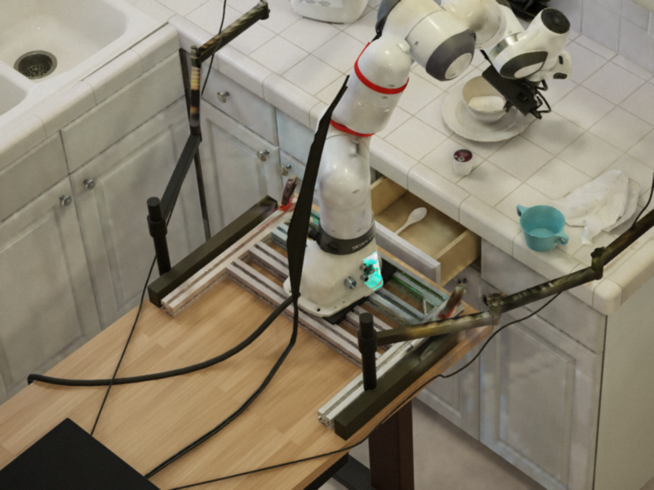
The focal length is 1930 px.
The range from the camera to the bowl @ (474, 89) is 14.7 feet.
A straight line from the crumpled white sheet @ (600, 210) to the blue measuring cup @ (543, 238) would be 0.6 feet long.
From the viewpoint of this photo, the surface at (600, 84) is 14.9 feet away.
From the look of it, the surface at (146, 195) is 16.4 feet from the camera.
The z-distance from the camera to the blue measuring cup @ (543, 238) is 13.5 feet.
